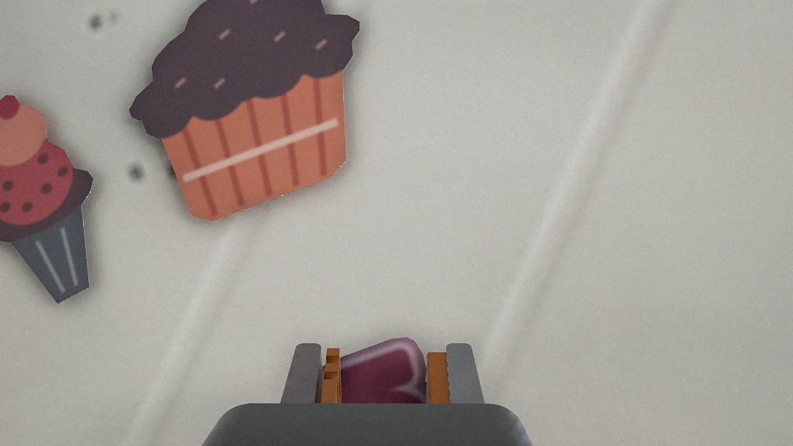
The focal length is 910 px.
- In this wrist-cam shot, is the cupcake cutout at pixel column 277, row 132 right of the fingers?
1. No
2. Yes
- 1
- If the end effector travels 0.02 m straight along where it's pointed, does it stop short of the cupcake cutout at pixel column 277, row 132?
1. No
2. Yes
- 2
